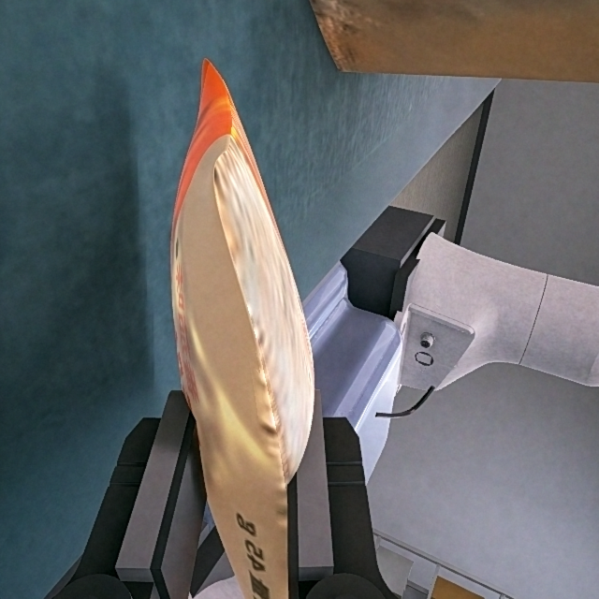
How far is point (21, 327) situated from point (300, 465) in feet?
0.312

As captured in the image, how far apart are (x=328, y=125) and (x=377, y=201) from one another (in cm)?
13.8

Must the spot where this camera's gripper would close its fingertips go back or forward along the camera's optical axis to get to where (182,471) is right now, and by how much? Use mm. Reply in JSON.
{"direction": "back", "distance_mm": 18}

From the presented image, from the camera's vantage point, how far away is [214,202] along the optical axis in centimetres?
5.6

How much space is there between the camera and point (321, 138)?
282 millimetres

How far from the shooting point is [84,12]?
0.131 m

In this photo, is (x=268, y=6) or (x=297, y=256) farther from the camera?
(x=297, y=256)

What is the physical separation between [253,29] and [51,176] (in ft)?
0.346

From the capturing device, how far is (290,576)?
75 mm

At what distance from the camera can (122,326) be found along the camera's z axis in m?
0.178

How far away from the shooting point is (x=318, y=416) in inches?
3.79

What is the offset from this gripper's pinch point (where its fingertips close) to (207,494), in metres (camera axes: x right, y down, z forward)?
(-0.008, 0.011, 0.002)

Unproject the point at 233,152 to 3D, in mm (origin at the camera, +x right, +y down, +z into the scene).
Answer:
(-10, -22, 76)

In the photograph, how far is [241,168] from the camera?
76 mm

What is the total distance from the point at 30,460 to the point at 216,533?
0.173m

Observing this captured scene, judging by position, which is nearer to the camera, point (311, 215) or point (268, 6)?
point (268, 6)

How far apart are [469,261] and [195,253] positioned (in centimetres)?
56.2

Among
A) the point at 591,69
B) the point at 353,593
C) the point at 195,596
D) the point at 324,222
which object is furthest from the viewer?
the point at 324,222

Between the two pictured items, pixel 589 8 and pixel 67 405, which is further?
pixel 589 8

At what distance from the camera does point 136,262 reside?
6.89 inches

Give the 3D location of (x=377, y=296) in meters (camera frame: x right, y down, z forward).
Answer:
(0.092, -0.004, 0.604)

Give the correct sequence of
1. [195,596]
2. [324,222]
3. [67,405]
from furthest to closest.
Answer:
[324,222]
[195,596]
[67,405]

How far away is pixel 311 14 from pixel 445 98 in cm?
33.9

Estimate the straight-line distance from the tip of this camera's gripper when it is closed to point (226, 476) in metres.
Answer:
0.013

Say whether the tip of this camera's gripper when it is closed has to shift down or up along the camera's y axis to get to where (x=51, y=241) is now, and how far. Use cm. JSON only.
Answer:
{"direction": "up", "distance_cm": 4.5}

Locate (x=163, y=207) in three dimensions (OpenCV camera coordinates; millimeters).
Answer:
(-48, -32, 180)

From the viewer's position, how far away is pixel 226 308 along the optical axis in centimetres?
6.5
